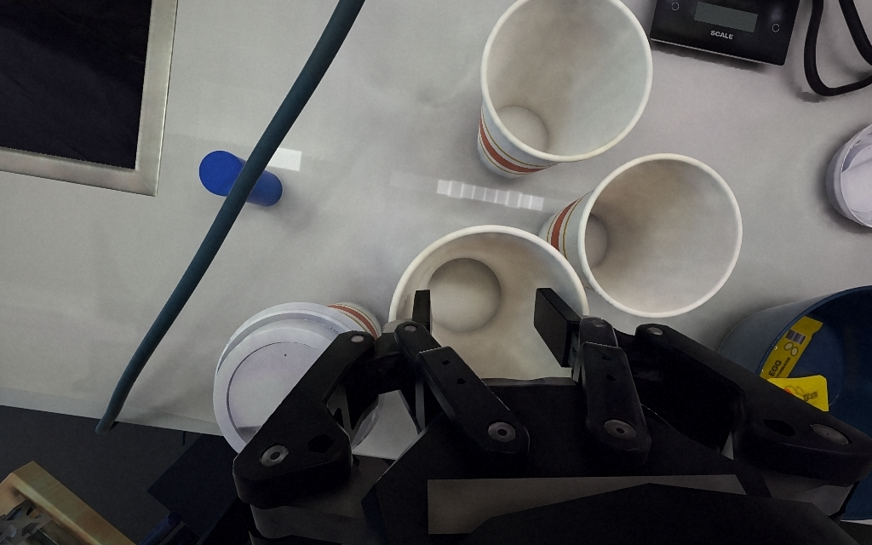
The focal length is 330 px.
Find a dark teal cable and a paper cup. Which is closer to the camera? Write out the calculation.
Dark teal cable: pixel (241, 189), depth ≈ 17.2 cm
Paper cup: pixel (552, 105), depth ≈ 25.6 cm
Depths: 17.2 < 25.6
Answer: dark teal cable
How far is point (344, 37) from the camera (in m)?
0.145
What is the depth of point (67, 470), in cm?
120.8
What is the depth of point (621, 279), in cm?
24.7
